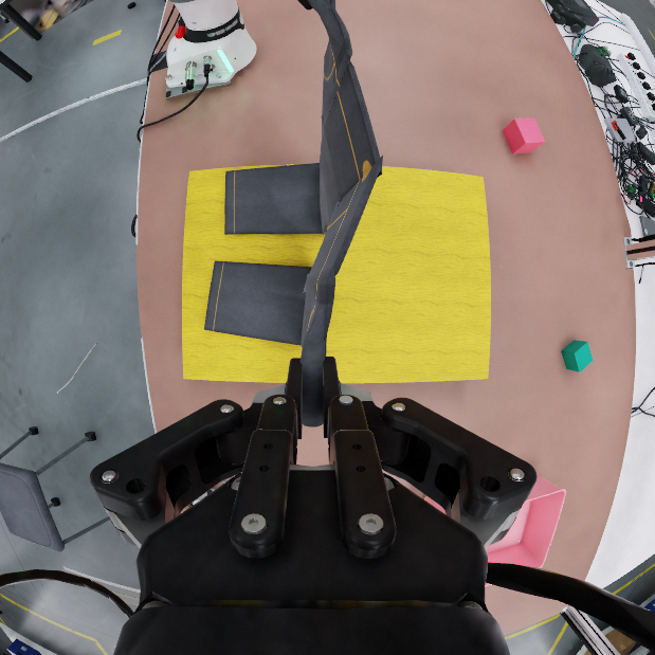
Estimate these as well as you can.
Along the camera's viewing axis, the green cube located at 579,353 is 58 cm out.
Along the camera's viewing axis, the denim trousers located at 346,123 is 20 cm out.
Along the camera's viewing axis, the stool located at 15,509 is 89 cm out.
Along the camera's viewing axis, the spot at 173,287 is 60 cm out.
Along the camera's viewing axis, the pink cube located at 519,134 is 55 cm out.
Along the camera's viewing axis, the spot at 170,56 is 49 cm out.
